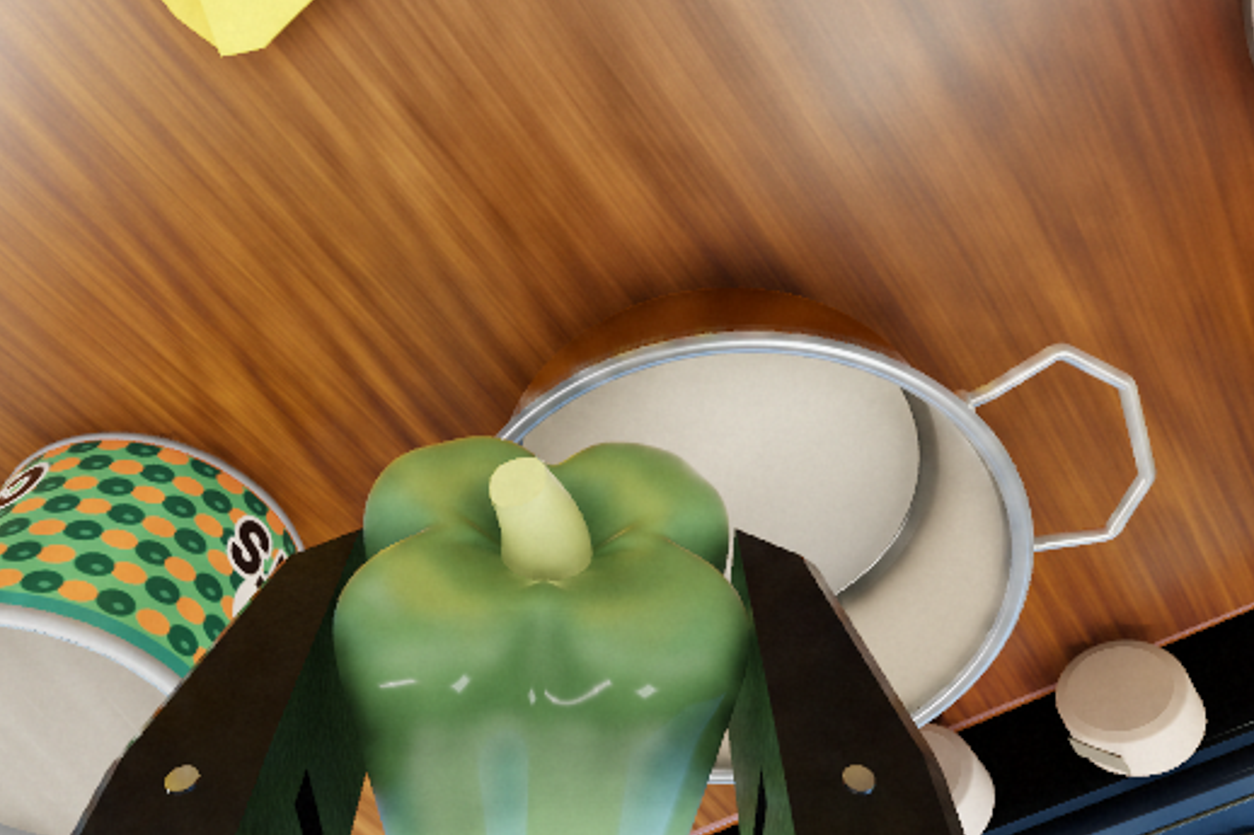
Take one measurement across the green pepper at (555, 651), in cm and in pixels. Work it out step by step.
True size: about 4.1 cm
Edges: (334, 651), (749, 651)
Size in the image = 749 - 334 = 415 px
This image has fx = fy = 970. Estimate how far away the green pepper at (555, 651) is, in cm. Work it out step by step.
Depth = focal length * true size / size in the image = 970 * 4.1 / 415 = 9.6 cm
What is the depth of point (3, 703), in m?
0.163
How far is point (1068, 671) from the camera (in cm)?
21.3
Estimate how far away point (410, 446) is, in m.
0.191
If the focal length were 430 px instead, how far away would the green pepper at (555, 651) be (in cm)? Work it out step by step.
Depth = focal length * true size / size in the image = 430 * 4.1 / 415 = 4.2 cm
